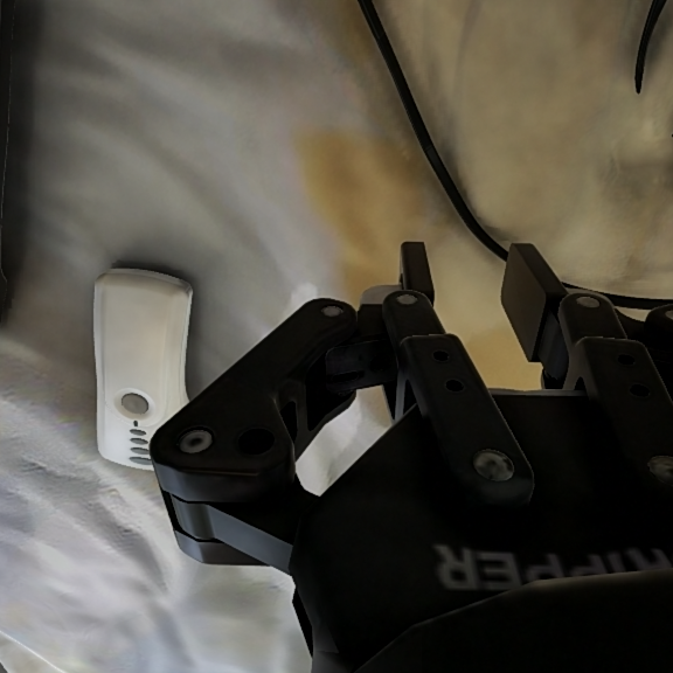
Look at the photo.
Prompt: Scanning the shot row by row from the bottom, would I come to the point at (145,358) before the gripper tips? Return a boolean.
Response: True.

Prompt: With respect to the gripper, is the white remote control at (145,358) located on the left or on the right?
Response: Confirmed: left.

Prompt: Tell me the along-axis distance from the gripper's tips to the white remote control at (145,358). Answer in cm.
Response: Looks like 5.4cm.

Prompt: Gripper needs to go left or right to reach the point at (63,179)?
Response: Looks like left.

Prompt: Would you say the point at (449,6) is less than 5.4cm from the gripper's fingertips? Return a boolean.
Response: false

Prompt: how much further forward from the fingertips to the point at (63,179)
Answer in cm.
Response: About 8.4cm.

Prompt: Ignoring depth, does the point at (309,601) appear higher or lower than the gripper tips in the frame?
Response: The point at (309,601) is lower in the frame.

